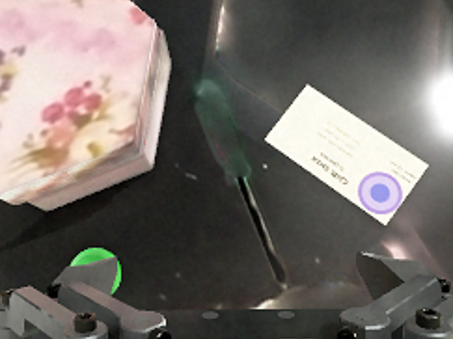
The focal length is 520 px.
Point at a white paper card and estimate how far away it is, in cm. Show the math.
Location: (388, 181)
Opposite edges: (287, 111), (406, 195)
Size in pixels = √((406 - 287)² + (195 - 111)²) = 146 px
True size ≈ 9.1 cm
Distance from the camera = focal length · true size / size in pixels = 520 · 9.1 / 146 = 32.4 cm
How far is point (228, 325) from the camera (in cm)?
13.4
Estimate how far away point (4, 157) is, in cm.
28.2
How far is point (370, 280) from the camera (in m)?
0.201
